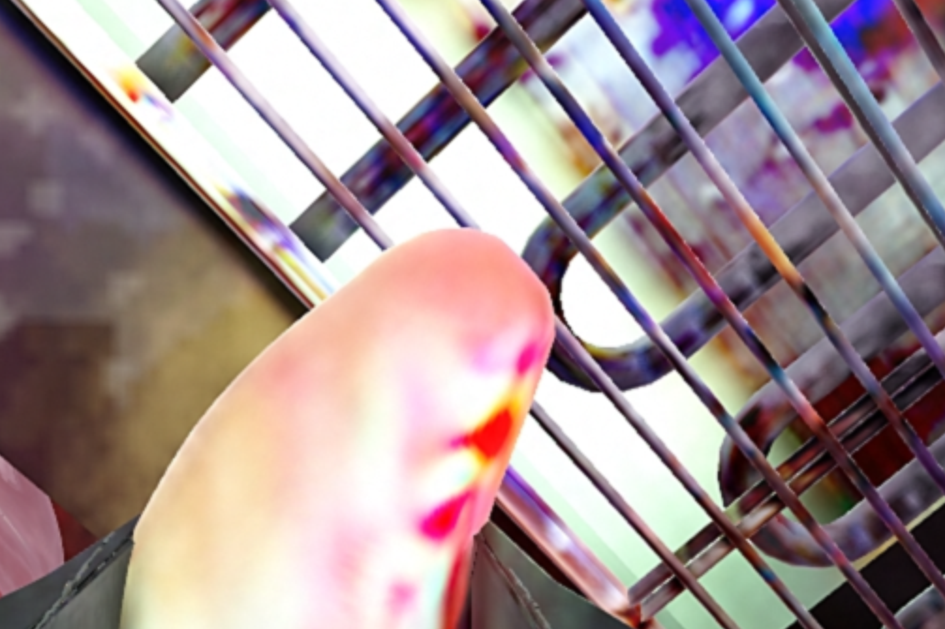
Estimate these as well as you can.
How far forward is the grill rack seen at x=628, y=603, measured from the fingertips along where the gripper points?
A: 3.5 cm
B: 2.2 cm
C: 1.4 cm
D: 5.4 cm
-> A
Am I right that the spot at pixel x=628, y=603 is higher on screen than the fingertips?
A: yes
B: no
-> B
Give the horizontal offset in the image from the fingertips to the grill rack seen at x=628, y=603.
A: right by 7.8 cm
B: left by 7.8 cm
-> A
